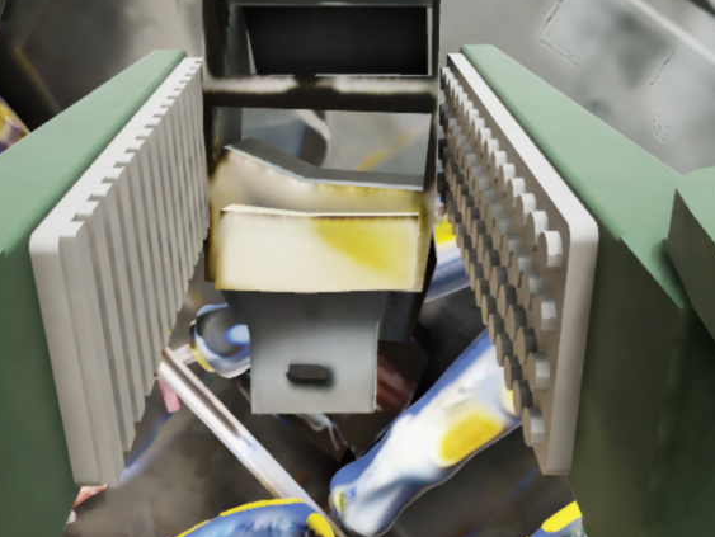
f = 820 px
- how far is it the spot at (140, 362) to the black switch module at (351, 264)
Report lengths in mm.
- approximately 41 millimeters
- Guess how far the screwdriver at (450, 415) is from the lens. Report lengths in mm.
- approximately 204 millimeters
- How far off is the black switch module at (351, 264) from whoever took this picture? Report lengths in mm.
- approximately 110 millimeters
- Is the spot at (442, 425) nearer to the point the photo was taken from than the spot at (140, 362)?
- nope
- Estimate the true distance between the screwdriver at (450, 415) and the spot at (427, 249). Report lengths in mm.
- approximately 100 millimeters
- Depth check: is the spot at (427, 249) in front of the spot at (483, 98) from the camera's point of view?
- nope
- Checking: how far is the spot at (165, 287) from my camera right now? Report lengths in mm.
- approximately 86 millimeters
